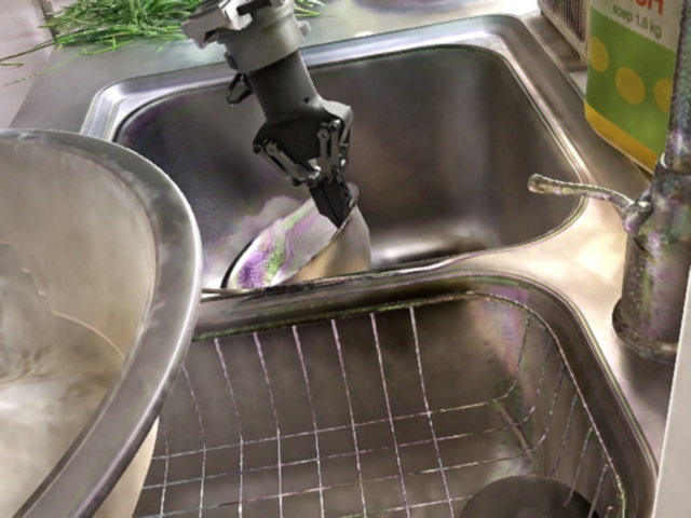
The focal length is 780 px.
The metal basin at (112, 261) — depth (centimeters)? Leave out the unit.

38.7

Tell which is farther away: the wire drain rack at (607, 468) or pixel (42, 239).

pixel (42, 239)

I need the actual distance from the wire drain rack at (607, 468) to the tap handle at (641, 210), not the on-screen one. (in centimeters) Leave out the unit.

11.8

